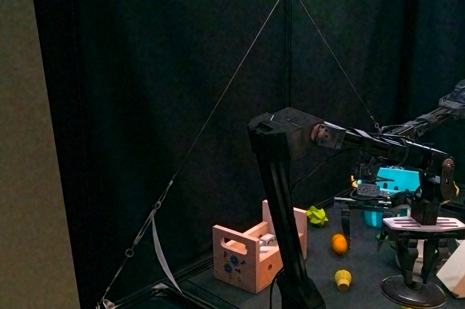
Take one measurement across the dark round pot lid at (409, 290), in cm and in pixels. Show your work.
Real span ≈ 12.3 cm
Opposite edges: (380, 283), (446, 300)
Span in pixels = √((446 - 380)² + (300 - 283)²) = 68 px
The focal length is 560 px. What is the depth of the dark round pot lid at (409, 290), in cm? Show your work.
Depth = focal length · real span / span in pixels = 560 · 12.3 / 68 = 101.3 cm
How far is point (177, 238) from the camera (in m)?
1.266
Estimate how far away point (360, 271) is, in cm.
132.5
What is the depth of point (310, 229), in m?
1.540
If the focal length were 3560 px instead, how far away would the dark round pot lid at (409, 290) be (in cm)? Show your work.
Depth = focal length · real span / span in pixels = 3560 · 12.3 / 68 = 643.9 cm
